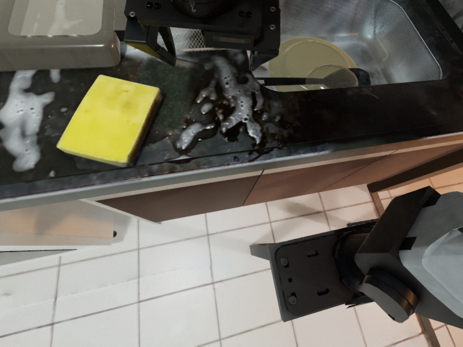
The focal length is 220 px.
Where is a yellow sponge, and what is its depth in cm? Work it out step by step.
Position in the image: (122, 106)
Opposite edges: (92, 160), (127, 80)
Apparent span = sqrt((127 - 92)^2 + (160 - 80)^2) = 87 px
True span: about 11.8 cm
Depth = focal length * true span / apparent span = 220 * 11.8 / 87 = 29.8 cm
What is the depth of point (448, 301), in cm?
13.1
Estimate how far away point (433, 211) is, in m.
0.15
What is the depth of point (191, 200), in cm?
67.6
